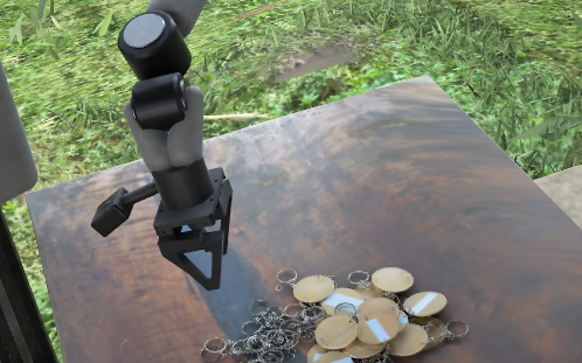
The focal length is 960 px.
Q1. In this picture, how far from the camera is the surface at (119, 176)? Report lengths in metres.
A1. 1.43

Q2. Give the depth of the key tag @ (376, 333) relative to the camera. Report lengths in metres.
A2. 1.11

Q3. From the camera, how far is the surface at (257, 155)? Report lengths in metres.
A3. 1.43

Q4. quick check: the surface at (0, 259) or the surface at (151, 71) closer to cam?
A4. surface at (151, 71)

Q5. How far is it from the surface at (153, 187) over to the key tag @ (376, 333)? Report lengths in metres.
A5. 0.31

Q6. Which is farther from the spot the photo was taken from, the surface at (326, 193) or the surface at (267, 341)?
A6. surface at (326, 193)

